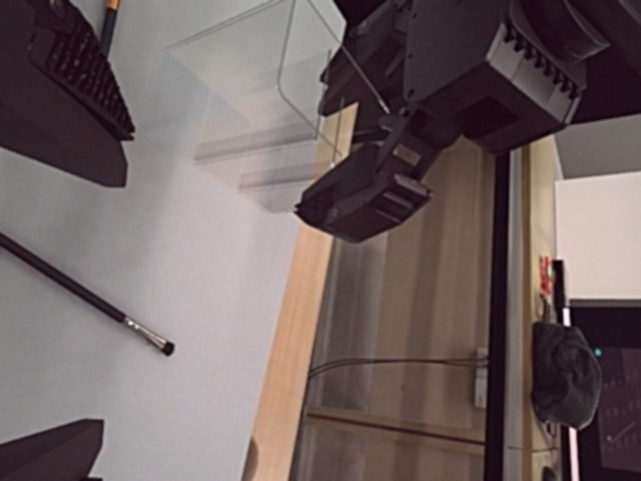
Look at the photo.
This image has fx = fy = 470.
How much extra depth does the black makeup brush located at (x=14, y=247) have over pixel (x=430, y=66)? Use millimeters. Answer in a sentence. I'd say 70 millimetres.
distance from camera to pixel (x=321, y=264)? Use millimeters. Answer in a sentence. That's 580 millimetres.
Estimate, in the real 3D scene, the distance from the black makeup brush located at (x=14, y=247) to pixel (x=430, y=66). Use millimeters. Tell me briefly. Approximately 236 millimetres.
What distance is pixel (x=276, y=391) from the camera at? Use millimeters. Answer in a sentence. Its depth is about 491 millimetres.
